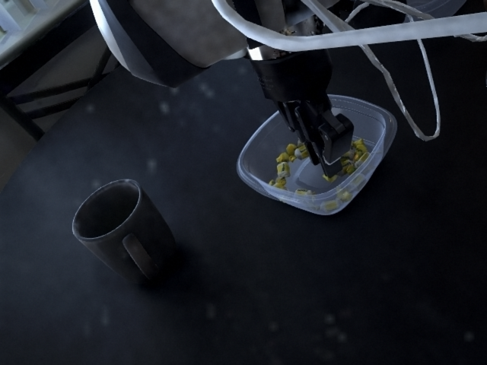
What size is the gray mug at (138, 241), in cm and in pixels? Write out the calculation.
Actual size ≈ 12.9 cm
Edge pixels: (91, 194), (167, 270)
Apparent size = sqrt((167 - 91)^2 + (270 - 194)^2) = 107 px
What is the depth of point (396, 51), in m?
0.71
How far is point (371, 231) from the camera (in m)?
0.50
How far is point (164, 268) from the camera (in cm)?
55.7
